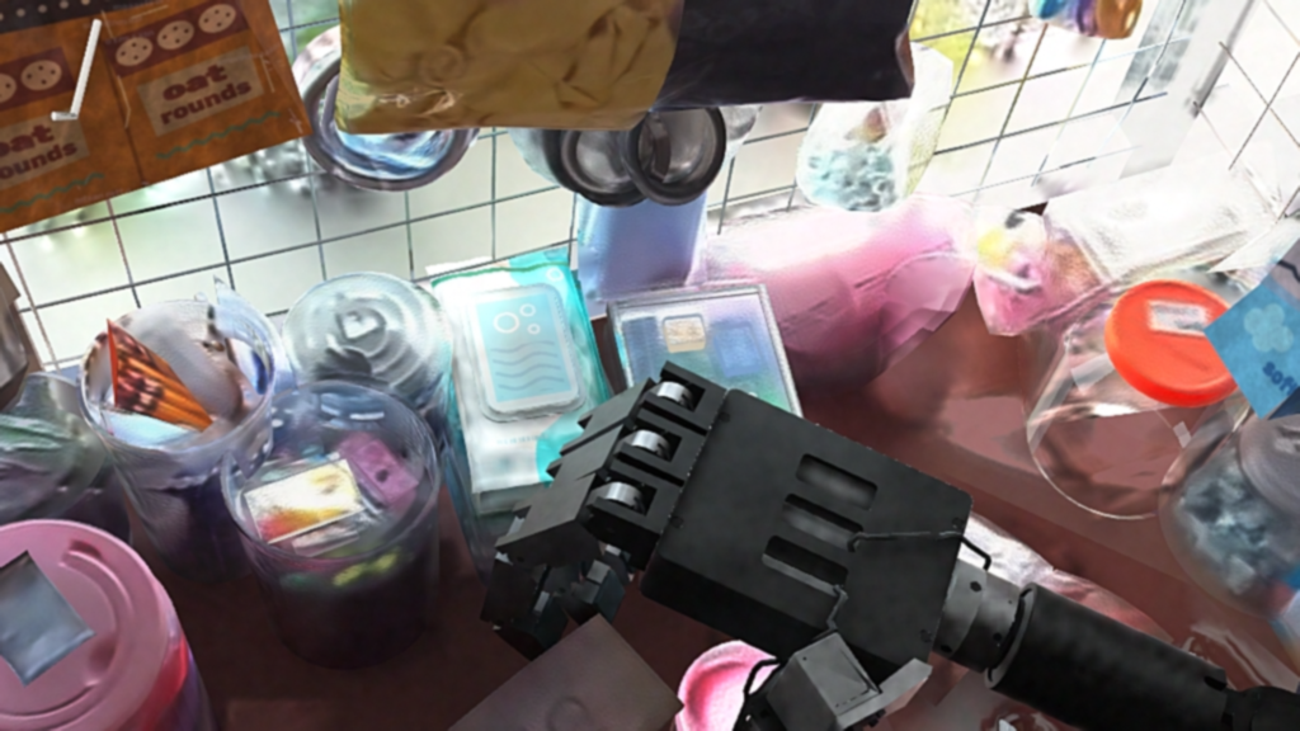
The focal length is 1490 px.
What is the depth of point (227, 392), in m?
0.873
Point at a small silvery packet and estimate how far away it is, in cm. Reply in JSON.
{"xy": [48, 619], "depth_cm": 71.9}
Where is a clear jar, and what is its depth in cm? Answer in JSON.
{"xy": [1075, 449], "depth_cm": 100.6}
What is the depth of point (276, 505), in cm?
85.4
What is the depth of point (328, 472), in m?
0.869
